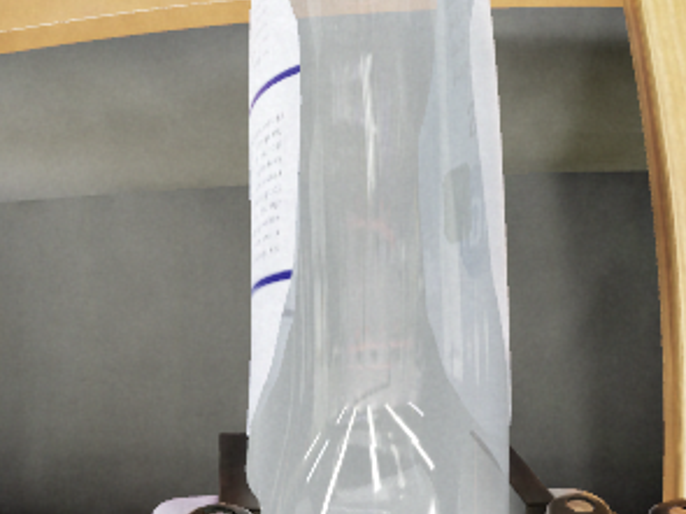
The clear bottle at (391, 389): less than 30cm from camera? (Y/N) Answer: Y
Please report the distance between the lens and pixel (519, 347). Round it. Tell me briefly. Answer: I'd say 50cm.
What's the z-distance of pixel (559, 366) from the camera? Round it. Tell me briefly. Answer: Around 50cm.
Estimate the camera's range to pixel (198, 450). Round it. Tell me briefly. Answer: Depth: 51cm.
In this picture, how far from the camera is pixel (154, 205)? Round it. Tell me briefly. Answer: Its depth is about 53cm.
